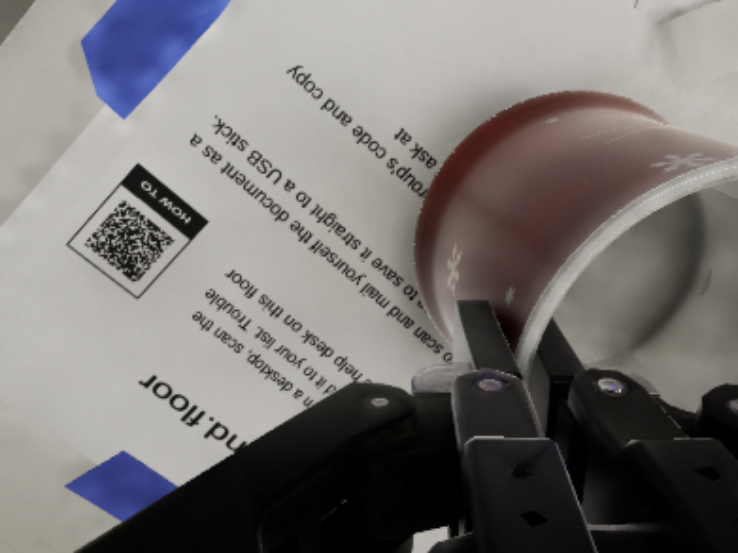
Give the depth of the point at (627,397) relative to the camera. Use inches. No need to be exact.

5 inches

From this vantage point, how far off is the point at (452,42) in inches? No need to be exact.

9 inches

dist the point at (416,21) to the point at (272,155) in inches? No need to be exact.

2 inches

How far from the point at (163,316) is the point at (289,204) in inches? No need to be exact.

2 inches

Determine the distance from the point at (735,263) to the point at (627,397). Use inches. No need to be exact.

4 inches

